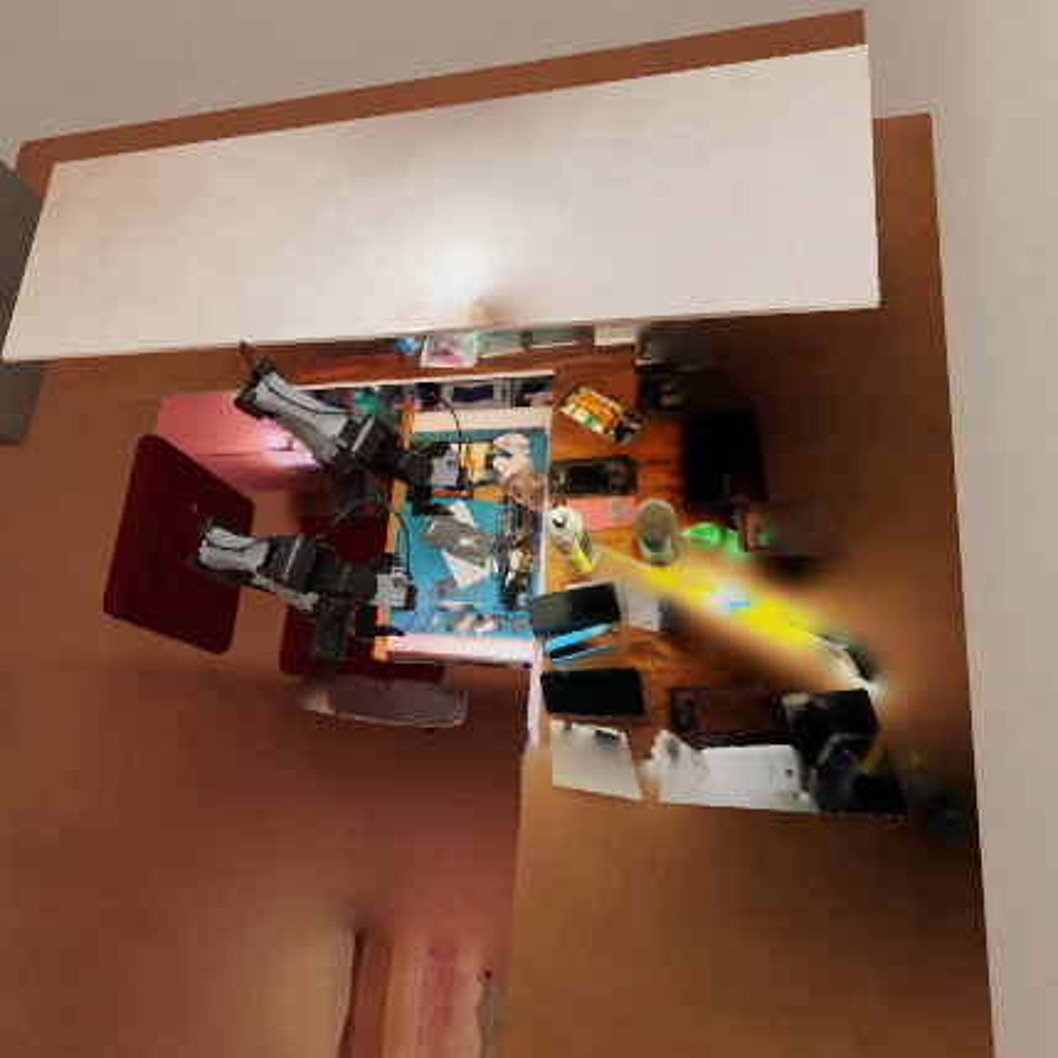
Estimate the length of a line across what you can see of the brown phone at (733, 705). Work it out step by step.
True size ≈ 16.2 cm
Edges: (673, 713), (769, 701)
Size in pixels = √((769 − 673)² + (713 − 701)²) = 97 px
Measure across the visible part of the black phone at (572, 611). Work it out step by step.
True size ≈ 16.7 cm
Edges: (530, 619), (618, 603)
Size in pixels = √((618 − 530)² + (619 − 603)²) = 89 px
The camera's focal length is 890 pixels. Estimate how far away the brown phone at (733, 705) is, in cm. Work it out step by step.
Distance = focal length × true size / size in pixels = 890 × 16.2 / 97 = 148.6 cm
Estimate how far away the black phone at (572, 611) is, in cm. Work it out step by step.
Distance = focal length × true size / size in pixels = 890 × 16.7 / 89 = 167.0 cm
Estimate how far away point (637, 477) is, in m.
1.714
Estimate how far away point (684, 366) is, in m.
1.745
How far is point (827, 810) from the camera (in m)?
1.431
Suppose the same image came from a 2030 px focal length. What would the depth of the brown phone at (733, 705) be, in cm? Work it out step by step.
Distance = focal length × true size / size in pixels = 2030 × 16.2 / 97 = 339.0 cm
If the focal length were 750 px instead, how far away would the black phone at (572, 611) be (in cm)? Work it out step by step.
Distance = focal length × true size / size in pixels = 750 × 16.7 / 89 = 140.7 cm
